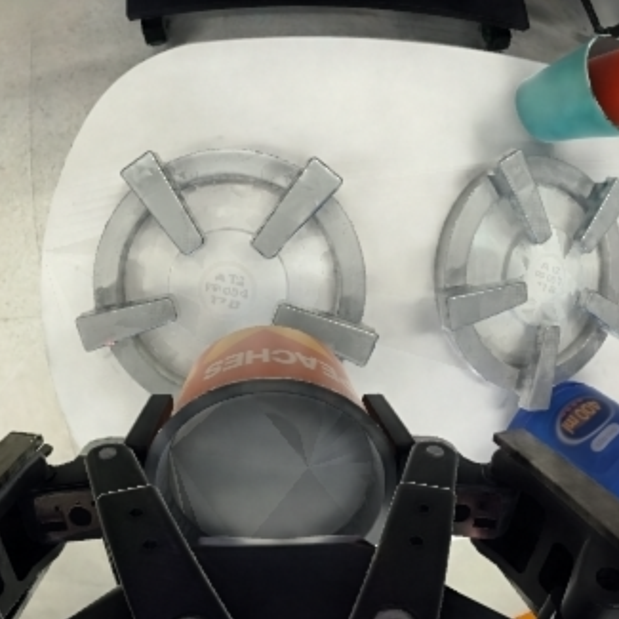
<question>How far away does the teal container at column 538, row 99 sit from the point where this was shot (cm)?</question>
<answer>18.5</answer>
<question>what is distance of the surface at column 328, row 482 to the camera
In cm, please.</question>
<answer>11.5</answer>
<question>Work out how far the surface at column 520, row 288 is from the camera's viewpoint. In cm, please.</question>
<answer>20.2</answer>
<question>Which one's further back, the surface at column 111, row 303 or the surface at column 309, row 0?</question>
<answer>surface at column 309, row 0</answer>
